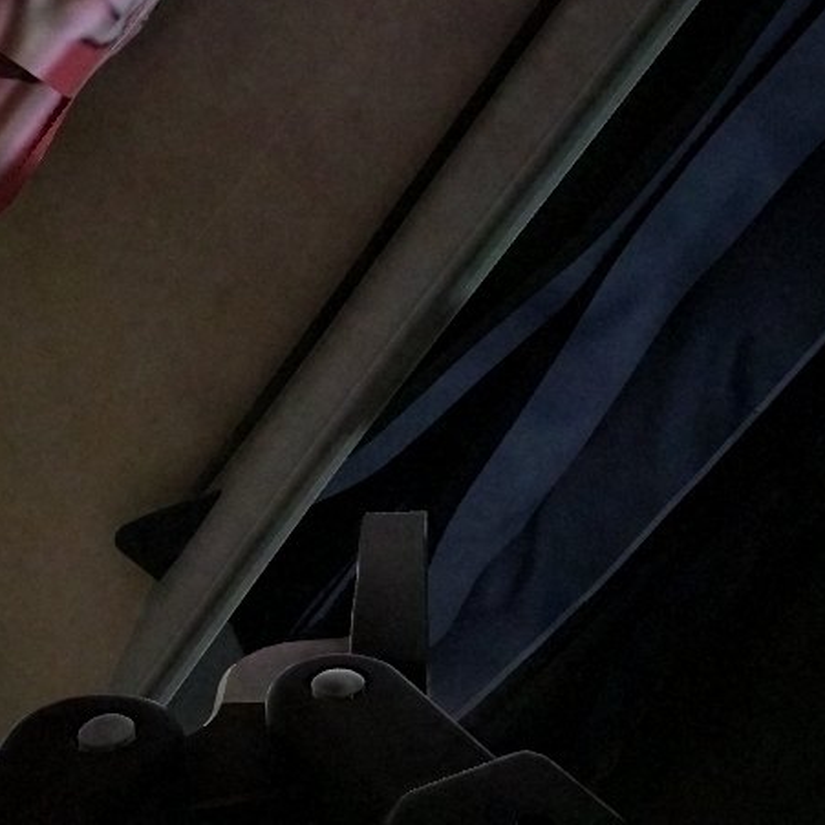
Question: What depth does the camera see point (22, 368) at?
Answer: around 37.2 cm

Question: State the gripper-frame displacement from the fingertips to point (85, 183).
Answer: left: 12.4 cm, up: 1.1 cm, forward: 19.7 cm

Question: Quick one: is point (22, 368) leftward of the tool tip? (Y/N)
Answer: Y

Question: How far away does point (661, 271) sit from the point where this was shot?
Answer: around 31.9 cm

